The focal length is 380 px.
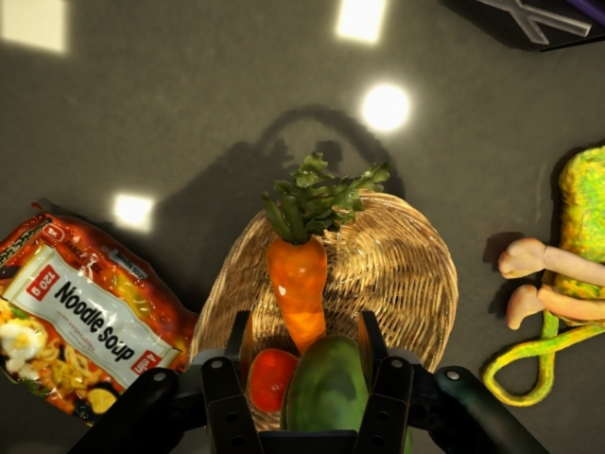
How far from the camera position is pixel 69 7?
0.244 metres

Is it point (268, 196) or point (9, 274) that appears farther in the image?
point (9, 274)

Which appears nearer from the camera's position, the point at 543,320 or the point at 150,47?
the point at 150,47

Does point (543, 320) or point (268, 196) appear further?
point (543, 320)

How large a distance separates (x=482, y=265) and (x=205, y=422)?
0.243m

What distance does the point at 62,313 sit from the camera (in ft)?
0.897

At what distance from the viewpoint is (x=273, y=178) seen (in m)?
0.278

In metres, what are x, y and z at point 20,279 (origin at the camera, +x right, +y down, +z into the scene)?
(-0.197, 0.037, 0.266)

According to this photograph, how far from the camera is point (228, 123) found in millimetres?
266

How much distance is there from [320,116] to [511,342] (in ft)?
0.805

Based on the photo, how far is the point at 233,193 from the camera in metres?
0.282

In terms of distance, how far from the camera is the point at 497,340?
32.1cm

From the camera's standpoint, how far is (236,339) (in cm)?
15.6

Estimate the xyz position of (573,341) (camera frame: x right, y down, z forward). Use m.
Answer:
(0.218, 0.093, 0.307)

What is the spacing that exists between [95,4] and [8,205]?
6.26 inches

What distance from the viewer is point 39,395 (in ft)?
0.943

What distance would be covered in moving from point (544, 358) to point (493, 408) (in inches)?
10.00

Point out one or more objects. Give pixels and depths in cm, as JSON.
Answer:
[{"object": "carrot", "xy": [302, 273], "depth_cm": 22.9}]
